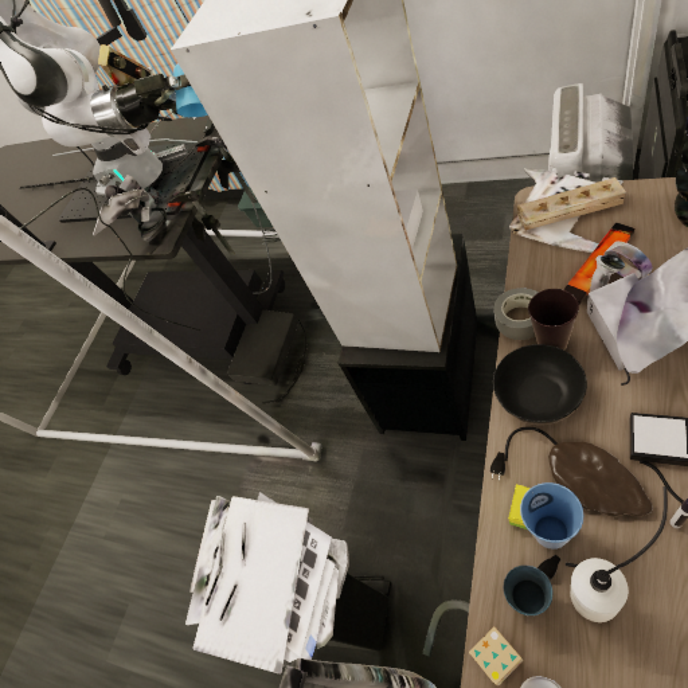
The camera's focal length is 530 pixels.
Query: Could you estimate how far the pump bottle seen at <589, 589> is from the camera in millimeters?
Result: 754mm
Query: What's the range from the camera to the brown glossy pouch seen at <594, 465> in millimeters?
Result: 947mm
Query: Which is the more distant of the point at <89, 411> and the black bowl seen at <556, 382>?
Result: The point at <89, 411>
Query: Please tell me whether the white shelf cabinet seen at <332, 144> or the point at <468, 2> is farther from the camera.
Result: The point at <468, 2>
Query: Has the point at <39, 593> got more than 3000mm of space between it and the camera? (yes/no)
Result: No
